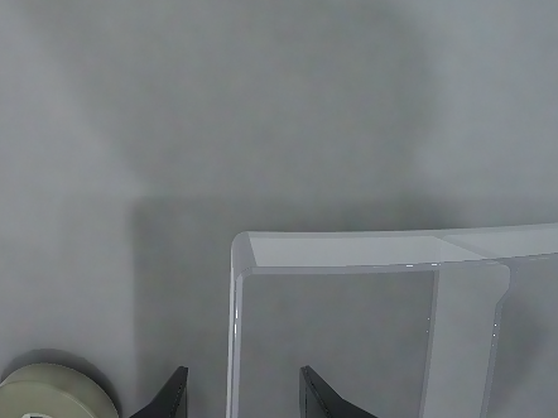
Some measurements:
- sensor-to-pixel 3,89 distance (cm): 16.1
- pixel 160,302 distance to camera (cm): 17.5
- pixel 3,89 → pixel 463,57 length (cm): 16.1
